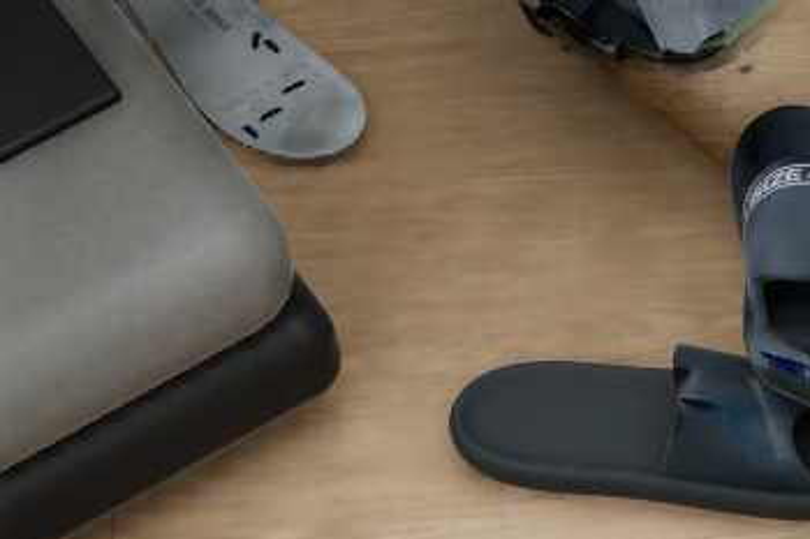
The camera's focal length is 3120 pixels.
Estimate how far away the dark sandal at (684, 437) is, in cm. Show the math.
True span ~ 9.4 cm
Endpoints: (676, 506), (696, 345)
Span in pixels = sqrt((696 - 676)**2 + (506 - 345)**2) = 162 px
Distance = focal length * true span / span in pixels = 3120 * 9.4 / 162 = 181.0 cm
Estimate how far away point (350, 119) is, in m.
1.958
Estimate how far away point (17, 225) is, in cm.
169.6
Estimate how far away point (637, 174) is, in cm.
192.6
